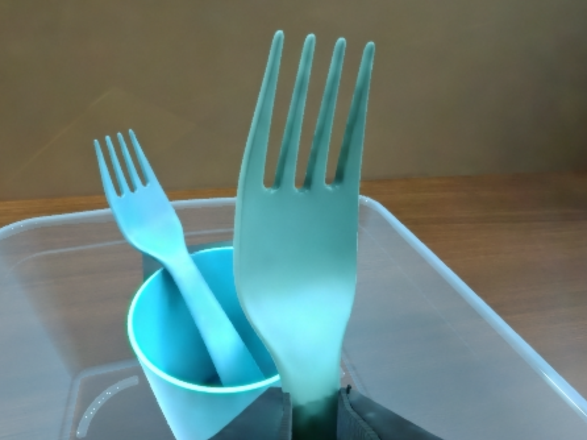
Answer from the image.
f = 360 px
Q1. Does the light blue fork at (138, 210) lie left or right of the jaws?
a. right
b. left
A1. b

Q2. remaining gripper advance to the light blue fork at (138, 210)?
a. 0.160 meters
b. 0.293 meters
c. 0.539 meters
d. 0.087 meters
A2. d

